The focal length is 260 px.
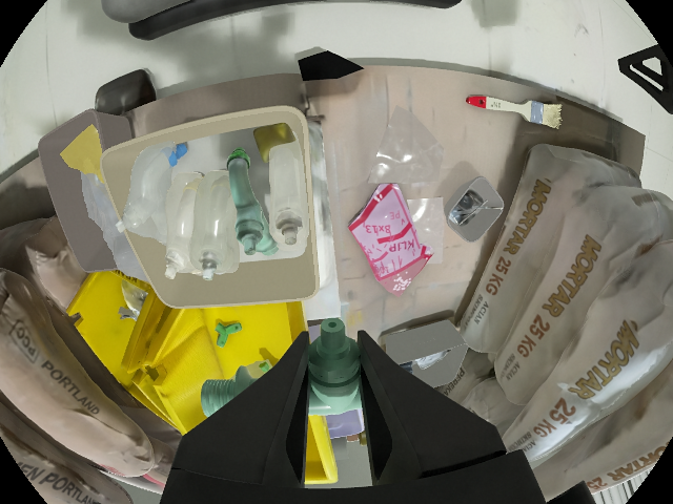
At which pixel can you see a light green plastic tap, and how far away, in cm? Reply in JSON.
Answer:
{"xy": [332, 394], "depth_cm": 9.7}

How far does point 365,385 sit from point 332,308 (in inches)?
9.60

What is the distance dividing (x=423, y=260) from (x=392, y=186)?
14.4 cm

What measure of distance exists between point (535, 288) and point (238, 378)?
1.314ft

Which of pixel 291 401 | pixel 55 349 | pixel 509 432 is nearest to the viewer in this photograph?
pixel 291 401

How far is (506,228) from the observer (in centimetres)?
37.3

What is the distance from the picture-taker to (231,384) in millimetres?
104

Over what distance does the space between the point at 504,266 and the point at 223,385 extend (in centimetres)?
43.0

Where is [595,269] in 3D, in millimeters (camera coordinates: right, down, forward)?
(302, 20, 202)

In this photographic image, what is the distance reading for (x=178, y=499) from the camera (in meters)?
0.025

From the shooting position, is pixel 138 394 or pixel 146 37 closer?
pixel 146 37

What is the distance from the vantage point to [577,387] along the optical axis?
0.193 m

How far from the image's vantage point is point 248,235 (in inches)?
7.68

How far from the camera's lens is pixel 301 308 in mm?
256

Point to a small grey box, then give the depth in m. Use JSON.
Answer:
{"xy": [486, 221], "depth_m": 0.366}

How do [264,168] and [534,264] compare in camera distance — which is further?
[534,264]

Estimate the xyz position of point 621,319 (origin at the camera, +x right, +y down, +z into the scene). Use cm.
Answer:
(29.7, 7.0, 15.2)

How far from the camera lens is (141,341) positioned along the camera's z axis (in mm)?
211

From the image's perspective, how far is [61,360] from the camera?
0.187 m
